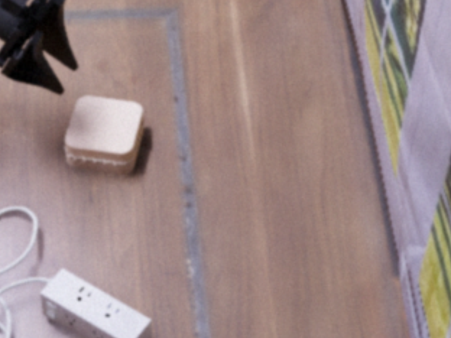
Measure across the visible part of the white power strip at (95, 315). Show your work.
Actual span ≈ 6.5 cm
Endpoints: (83, 337), (109, 294)
Apparent span = sqrt((109 - 83)^2 + (337 - 294)^2) = 50 px
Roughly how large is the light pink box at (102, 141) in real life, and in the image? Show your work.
Actual span ≈ 10.8 cm
Endpoints: (98, 171), (109, 98)
Apparent span = sqrt((109 - 98)^2 + (171 - 98)^2) = 74 px
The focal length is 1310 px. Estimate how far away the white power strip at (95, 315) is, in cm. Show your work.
Depth = focal length * actual span / apparent span = 1310 * 6.5 / 50 = 170.3 cm
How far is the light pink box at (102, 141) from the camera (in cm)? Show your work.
Depth = focal length * actual span / apparent span = 1310 * 10.8 / 74 = 191.2 cm
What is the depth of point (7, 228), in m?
1.774
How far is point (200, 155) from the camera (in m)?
1.891
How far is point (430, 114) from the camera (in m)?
1.482
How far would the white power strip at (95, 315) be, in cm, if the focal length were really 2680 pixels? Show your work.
Depth = focal length * actual span / apparent span = 2680 * 6.5 / 50 = 348.4 cm
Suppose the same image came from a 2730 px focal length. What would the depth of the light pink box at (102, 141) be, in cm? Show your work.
Depth = focal length * actual span / apparent span = 2730 * 10.8 / 74 = 398.4 cm
